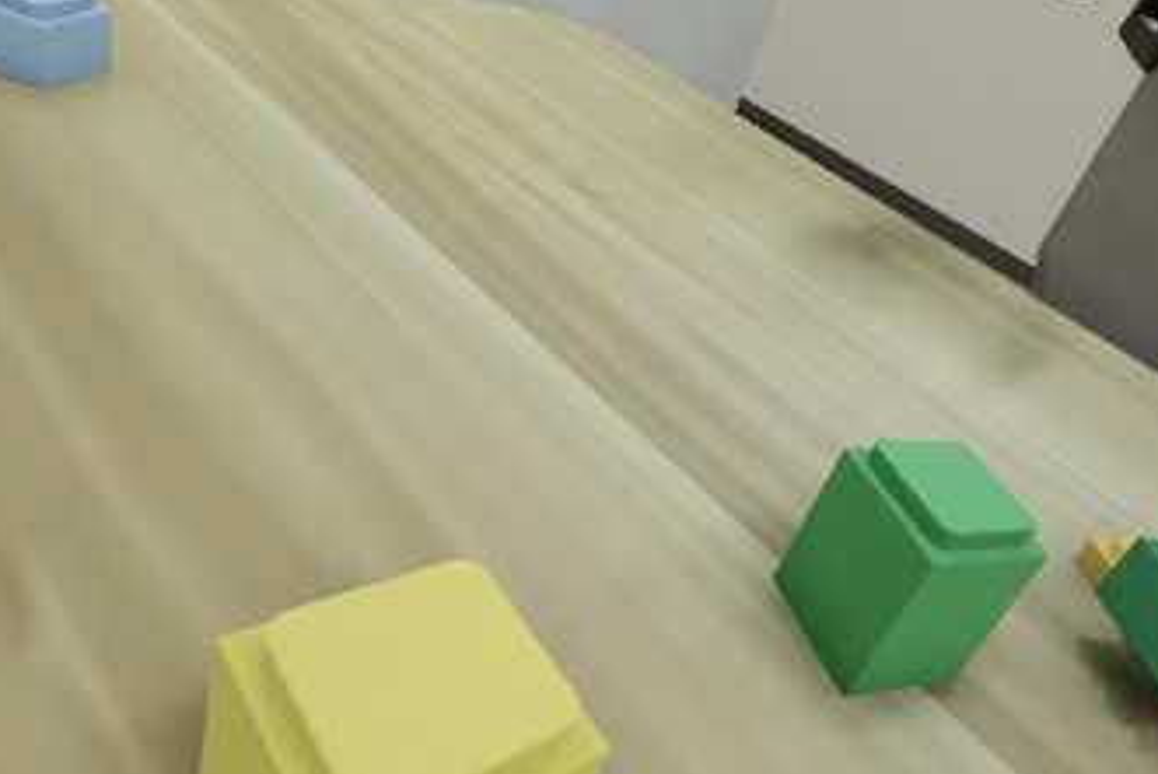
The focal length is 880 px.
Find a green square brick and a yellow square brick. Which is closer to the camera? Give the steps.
Green square brick: at (949, 565), depth ≈ 15.7 cm
Yellow square brick: at (456, 733), depth ≈ 9.0 cm
Comparison: 9.0 < 15.7
Answer: yellow square brick
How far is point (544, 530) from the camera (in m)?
0.182
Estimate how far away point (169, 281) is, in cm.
20.5
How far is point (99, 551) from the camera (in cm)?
14.1
